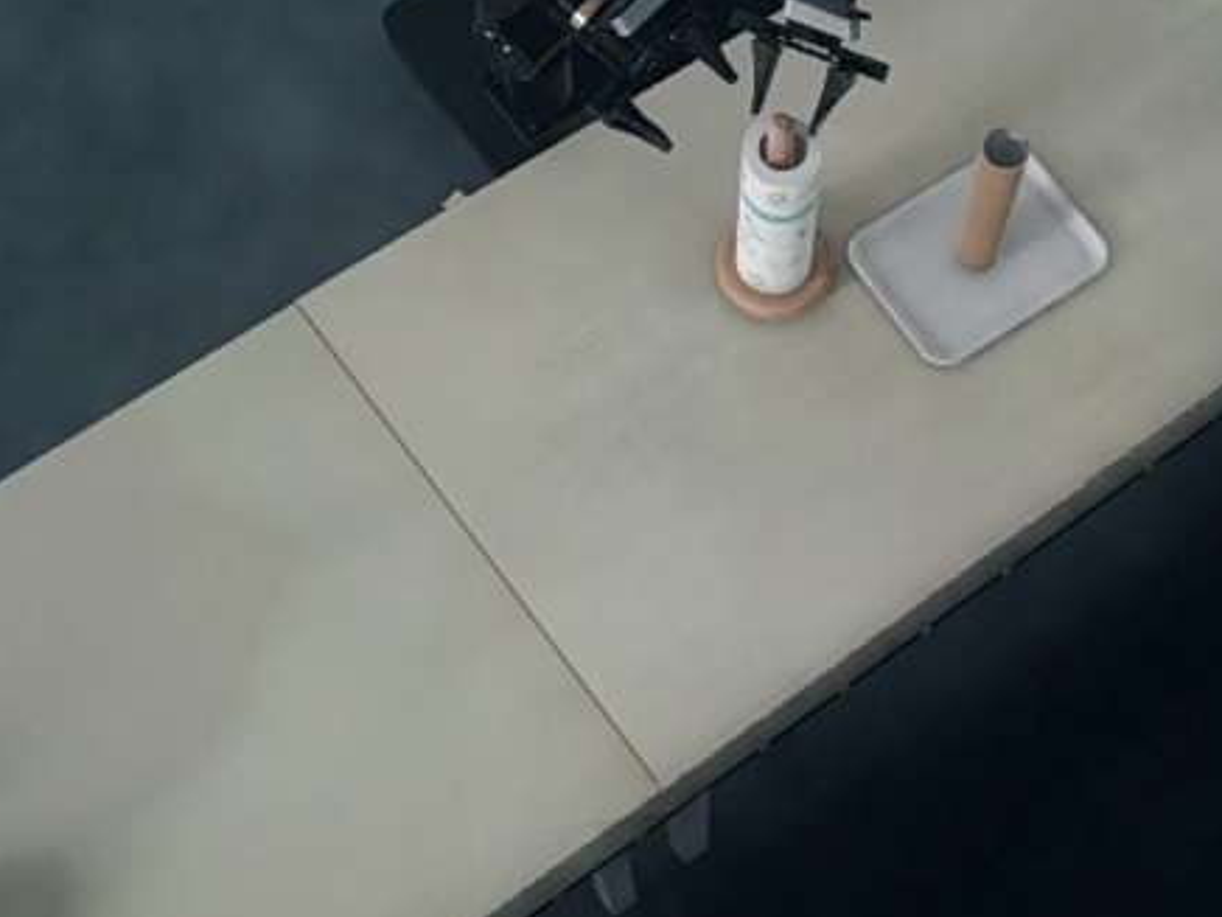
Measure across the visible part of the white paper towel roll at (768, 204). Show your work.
Actual size ≈ 7.9 cm
Opposite edges: (740, 201), (815, 209)
Size in pixels = √((815 - 740)² + (209 - 201)²) = 75 px
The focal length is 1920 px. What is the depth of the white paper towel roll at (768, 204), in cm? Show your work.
Depth = focal length × actual size / size in pixels = 1920 × 7.9 / 75 = 202.2 cm
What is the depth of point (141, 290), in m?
2.939
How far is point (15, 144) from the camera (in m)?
3.013
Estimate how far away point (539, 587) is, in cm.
203.6
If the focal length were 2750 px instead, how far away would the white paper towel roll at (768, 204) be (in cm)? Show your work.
Depth = focal length × actual size / size in pixels = 2750 × 7.9 / 75 = 289.7 cm
